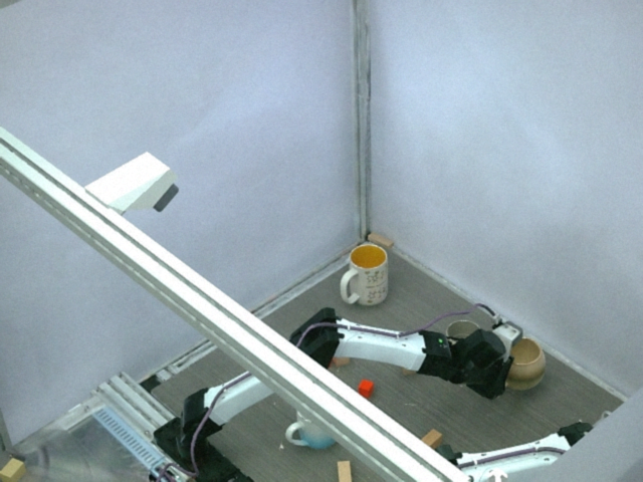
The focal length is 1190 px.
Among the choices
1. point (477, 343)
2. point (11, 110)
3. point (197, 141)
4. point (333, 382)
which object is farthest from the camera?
point (197, 141)

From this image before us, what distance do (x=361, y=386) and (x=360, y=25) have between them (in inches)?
31.03

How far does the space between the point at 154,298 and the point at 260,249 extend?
30.7cm

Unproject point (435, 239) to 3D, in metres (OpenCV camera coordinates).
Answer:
(0.271, -0.004, 2.833)

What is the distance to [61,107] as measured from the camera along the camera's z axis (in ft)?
7.221

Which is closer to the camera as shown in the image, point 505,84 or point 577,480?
point 577,480

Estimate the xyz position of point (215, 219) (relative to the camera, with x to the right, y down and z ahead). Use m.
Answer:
(-0.235, -0.048, 2.636)

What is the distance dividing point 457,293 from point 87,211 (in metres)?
1.480

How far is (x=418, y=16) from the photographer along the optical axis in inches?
98.49

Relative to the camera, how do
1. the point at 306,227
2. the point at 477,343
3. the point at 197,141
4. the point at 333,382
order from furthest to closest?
1. the point at 306,227
2. the point at 197,141
3. the point at 477,343
4. the point at 333,382

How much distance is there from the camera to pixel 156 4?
7.354 ft

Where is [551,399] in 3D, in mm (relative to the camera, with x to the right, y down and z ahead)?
(490, 338, 2538)

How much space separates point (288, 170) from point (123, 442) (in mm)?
719

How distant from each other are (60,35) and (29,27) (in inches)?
2.68

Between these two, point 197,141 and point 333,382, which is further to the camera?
point 197,141

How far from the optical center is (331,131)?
2.773m

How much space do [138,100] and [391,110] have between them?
2.158ft

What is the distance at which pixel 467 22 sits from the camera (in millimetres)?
2397

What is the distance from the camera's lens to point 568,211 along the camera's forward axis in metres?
2.437

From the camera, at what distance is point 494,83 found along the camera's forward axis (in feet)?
7.947

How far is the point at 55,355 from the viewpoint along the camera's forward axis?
97.88 inches

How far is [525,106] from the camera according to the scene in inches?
93.92

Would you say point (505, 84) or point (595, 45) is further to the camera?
point (505, 84)
